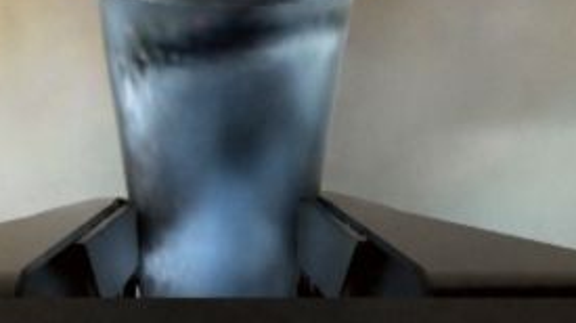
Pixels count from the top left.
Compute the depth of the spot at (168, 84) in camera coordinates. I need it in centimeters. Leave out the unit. 14.9
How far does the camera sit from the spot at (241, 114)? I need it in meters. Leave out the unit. 0.151
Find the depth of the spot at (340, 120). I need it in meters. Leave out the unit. 0.199
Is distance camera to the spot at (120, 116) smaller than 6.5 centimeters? No
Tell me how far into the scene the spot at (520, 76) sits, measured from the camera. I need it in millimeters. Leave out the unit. 197
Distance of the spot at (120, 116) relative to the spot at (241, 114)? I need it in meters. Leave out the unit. 0.018
